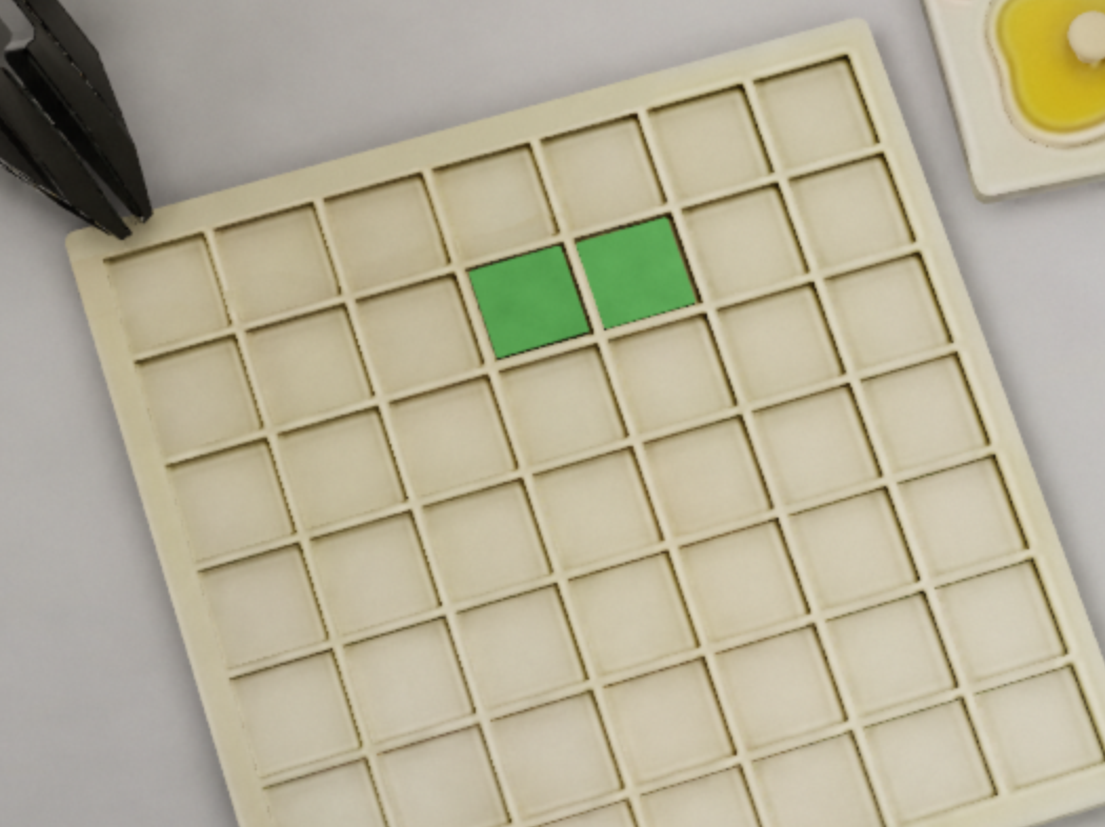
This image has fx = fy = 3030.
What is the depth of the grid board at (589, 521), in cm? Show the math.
True size: about 21.5 cm
Edges: (185, 643), (1005, 396)
Size in the image = sqrt((1005 - 185)^2 + (643 - 396)^2) = 856 px
Distance from the camera = focal length * true size / size in the image = 3030 * 21.5 / 856 = 76.1 cm
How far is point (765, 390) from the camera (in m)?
0.77
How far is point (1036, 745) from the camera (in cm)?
75.2
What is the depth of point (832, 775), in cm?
74.7
